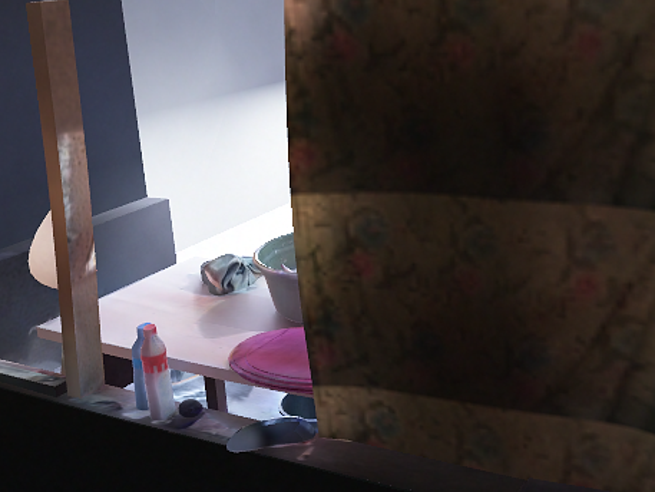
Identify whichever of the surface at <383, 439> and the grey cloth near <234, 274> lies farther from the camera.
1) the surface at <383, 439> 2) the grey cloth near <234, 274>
2
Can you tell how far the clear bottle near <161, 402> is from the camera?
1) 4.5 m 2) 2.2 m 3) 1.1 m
2
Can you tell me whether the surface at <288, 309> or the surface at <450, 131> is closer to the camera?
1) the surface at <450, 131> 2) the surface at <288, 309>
1
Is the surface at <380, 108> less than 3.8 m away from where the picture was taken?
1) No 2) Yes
2
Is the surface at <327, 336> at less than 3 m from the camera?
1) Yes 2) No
1
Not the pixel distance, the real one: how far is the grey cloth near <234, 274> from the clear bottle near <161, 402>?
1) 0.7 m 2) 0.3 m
1
